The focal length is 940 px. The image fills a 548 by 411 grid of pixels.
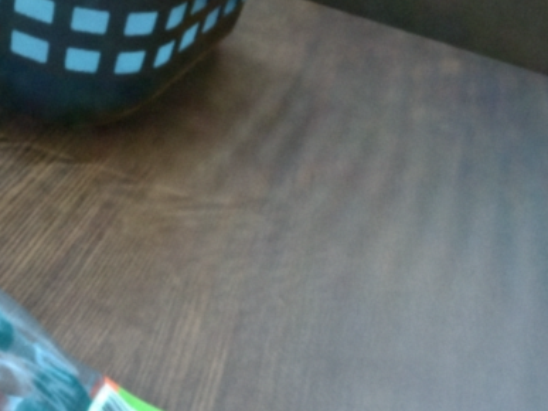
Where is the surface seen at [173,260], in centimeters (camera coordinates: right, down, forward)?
(-4.6, 2.5, 43.6)

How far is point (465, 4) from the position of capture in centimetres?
75.6

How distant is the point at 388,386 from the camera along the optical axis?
405 mm

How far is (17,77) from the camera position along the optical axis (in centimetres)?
47.0

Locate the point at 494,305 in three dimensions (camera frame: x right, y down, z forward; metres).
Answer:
(0.102, 0.047, 0.478)

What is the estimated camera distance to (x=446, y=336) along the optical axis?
1.462 ft

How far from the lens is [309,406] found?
382mm

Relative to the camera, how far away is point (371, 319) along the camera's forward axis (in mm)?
441

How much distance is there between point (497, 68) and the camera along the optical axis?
75.2 centimetres

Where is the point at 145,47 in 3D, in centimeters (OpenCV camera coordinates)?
(-6.5, -8.0, 47.2)

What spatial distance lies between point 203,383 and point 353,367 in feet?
0.226

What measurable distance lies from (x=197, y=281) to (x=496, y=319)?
0.142 m

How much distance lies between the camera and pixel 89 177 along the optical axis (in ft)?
1.559

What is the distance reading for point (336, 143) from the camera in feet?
1.898
